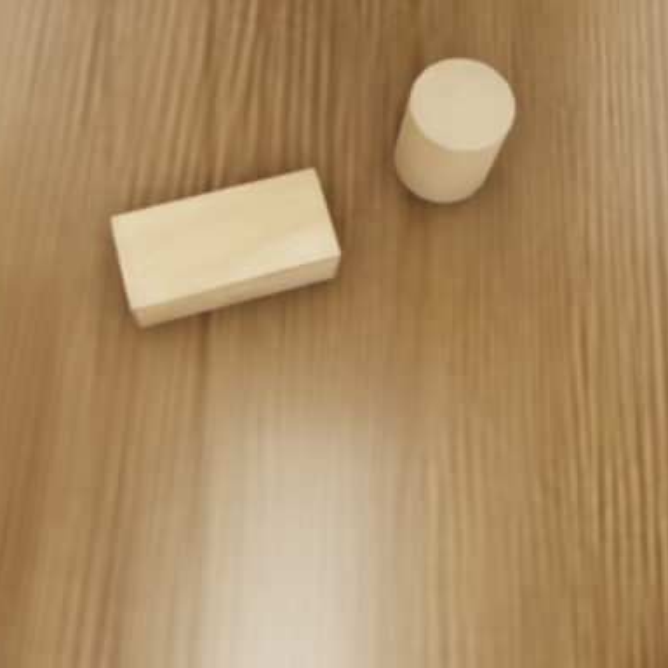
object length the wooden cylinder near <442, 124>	0.04 metres
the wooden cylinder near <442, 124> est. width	0.03 metres
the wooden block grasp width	0.03 metres
